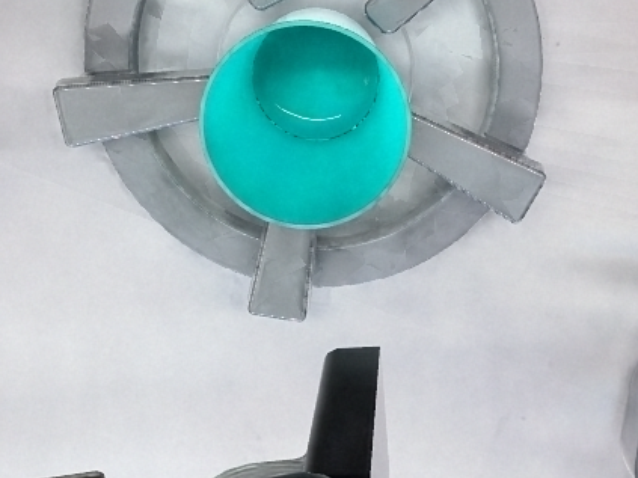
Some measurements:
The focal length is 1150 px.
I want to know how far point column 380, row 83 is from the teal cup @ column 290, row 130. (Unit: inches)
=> 1.2 in
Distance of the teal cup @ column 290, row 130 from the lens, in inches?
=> 13.1 in
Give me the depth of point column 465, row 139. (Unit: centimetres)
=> 32.5 cm
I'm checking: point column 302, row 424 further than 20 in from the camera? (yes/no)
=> no
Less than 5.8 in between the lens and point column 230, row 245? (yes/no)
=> no
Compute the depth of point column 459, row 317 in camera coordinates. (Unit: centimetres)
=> 36.9 cm
